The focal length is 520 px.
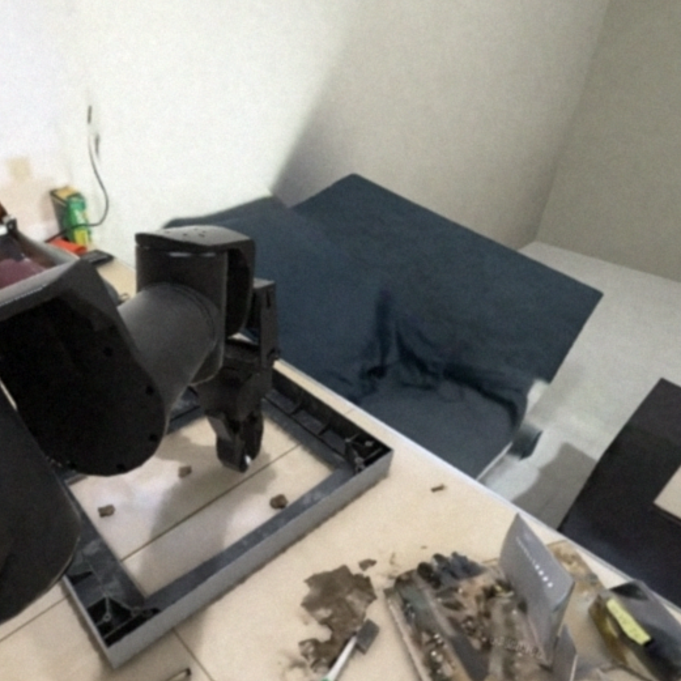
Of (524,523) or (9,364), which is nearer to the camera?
(9,364)

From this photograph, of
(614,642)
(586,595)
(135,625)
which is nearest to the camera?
(135,625)

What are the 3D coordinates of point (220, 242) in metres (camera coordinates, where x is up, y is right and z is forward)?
(0.080, -0.101, 0.425)

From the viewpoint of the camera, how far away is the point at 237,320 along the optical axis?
495 millimetres

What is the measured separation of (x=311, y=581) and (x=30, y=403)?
1.266ft

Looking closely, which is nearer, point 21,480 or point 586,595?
point 21,480

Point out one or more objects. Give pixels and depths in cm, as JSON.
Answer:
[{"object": "large circuit board", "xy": [459, 630], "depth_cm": 50.4}]

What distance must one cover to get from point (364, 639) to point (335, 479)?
0.693 feet

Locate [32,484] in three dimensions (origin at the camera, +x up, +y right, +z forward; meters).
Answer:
(-0.063, -0.137, 0.211)

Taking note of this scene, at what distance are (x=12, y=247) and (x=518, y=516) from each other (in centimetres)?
81.9

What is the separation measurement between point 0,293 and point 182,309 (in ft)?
0.52

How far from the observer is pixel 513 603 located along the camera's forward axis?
0.52 m

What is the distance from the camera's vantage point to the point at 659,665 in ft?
1.58

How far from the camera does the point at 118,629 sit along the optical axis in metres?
0.45

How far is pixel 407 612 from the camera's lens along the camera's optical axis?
51.6 cm

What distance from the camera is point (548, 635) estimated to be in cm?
47.6

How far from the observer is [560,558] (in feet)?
1.96

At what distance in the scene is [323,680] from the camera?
44.9 cm
